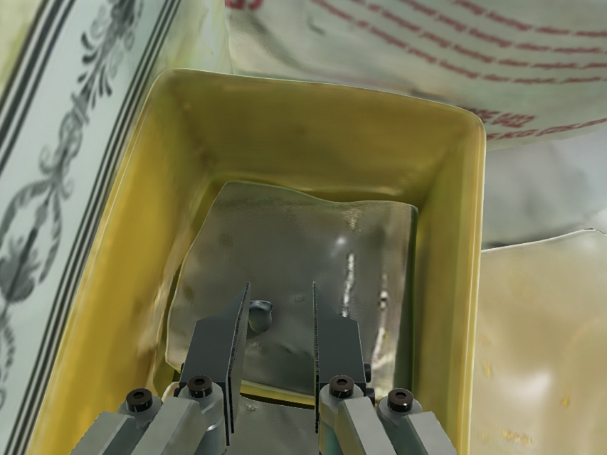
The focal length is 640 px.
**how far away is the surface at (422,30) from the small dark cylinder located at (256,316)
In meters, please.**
As the crow flies, the small dark cylinder located at (256,316) to the surface at (422,30) is 0.144 m.

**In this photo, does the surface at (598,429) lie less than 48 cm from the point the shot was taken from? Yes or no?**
yes

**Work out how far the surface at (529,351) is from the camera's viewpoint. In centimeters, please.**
The estimated depth of the surface at (529,351) from the camera is 32.7 cm.

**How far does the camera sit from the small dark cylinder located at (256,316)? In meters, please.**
The small dark cylinder located at (256,316) sits 0.285 m from the camera.

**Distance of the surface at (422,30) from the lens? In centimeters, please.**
The surface at (422,30) lies at roughly 27.3 cm from the camera.

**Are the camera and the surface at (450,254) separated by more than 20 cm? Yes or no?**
yes

